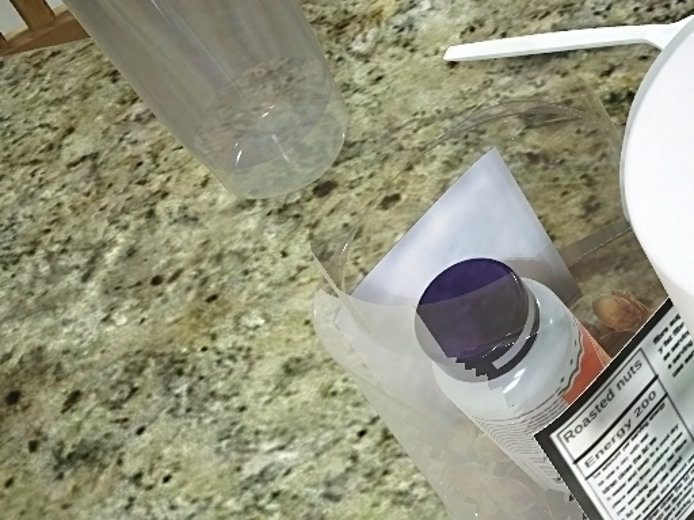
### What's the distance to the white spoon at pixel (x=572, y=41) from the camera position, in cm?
95.9 centimeters

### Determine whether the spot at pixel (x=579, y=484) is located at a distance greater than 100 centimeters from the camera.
No

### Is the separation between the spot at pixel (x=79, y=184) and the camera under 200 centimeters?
Yes

